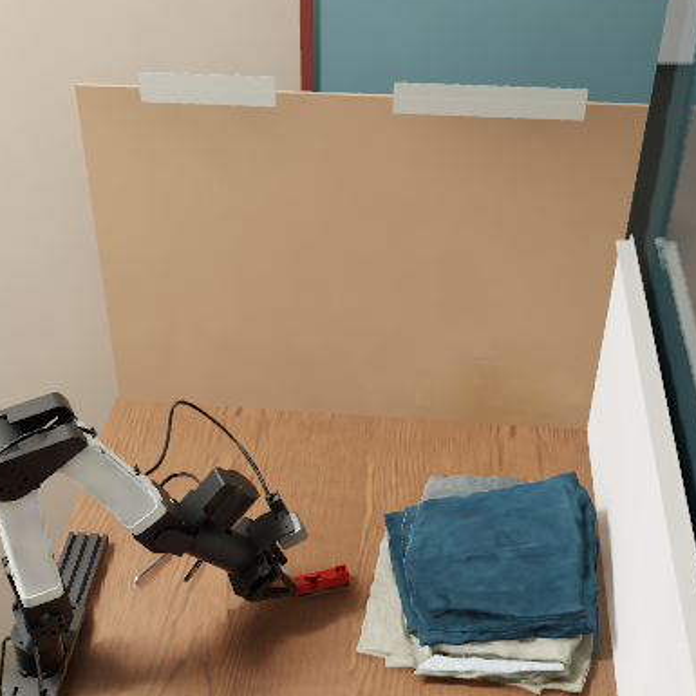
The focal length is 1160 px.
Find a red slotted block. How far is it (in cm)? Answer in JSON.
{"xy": [313, 586], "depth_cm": 170.7}
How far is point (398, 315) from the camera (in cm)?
189.0
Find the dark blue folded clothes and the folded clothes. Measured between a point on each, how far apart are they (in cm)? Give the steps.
Dark blue folded clothes: pixel (438, 555), depth ≈ 165.5 cm
Folded clothes: pixel (548, 667), depth ≈ 154.9 cm
Offset in the image plane ≈ 18.7 cm
Depth offset = 165.5 - 154.9 = 10.6 cm
Straight-line distance = √(offset in the image plane² + depth offset²) = √(18.7² + 10.6²) = 21.5 cm
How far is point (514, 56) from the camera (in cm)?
161.7
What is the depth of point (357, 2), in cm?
159.7
